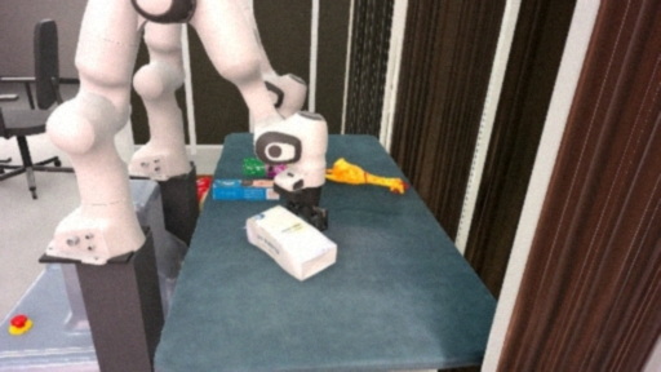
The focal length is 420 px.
If you measured from the camera, would the yellow rubber chicken near 341,169 or the white rectangular pack near 291,242 be closer?

the white rectangular pack

I'm trying to tell which is farther from the camera, the surface at 35,299 or the surface at 297,162.

the surface at 35,299

Quick sanity check: the surface at 178,154 more than 85 cm out from the camera?

yes

the depth at the surface at 87,180, in cm?

around 95 cm

Depth comparison between the surface at 145,304 and the surface at 364,180: which is farther?

the surface at 364,180

Distance of the yellow rubber chicken near 341,169 relative to the white rectangular pack near 291,242, in cm?

around 54 cm

What's the camera depth reading for the surface at 169,184, in cm?

around 149 cm

